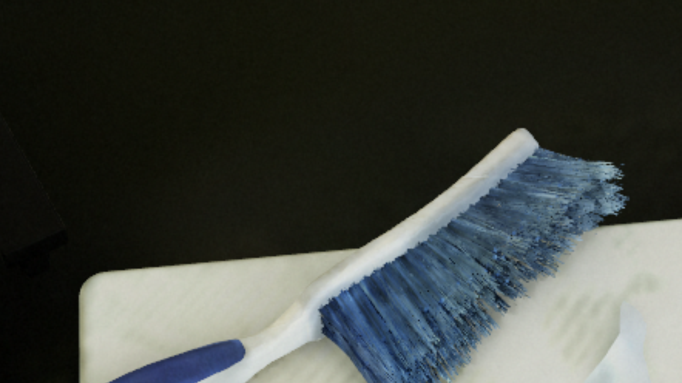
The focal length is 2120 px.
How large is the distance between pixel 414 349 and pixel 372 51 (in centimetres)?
141.7

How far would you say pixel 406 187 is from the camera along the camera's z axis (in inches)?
89.02

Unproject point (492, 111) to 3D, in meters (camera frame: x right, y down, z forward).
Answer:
(0.167, -0.087, 2.318)

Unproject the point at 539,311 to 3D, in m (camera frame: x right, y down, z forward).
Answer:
(0.097, 0.058, 1.030)

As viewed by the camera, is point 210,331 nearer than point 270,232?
Yes

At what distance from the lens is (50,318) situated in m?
2.18

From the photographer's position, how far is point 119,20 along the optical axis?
7.961ft

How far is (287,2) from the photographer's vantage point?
2431 mm

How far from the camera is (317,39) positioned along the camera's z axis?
2394 millimetres

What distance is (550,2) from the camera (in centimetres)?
241.0

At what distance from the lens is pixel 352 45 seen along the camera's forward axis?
2386 millimetres

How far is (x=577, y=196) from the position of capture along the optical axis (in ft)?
3.36

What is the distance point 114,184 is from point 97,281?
123.8 centimetres

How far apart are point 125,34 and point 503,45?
1.411ft

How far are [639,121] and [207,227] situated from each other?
0.48m

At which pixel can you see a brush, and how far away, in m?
[531,195], 1.022 m

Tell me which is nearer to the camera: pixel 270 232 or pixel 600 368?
pixel 600 368
